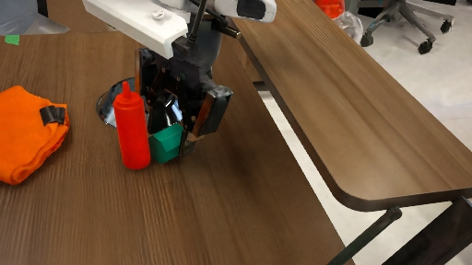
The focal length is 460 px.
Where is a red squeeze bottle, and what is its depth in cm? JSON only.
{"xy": [132, 159], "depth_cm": 55.4}
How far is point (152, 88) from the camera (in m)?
0.549
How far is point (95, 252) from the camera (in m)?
0.461
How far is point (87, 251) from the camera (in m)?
0.461
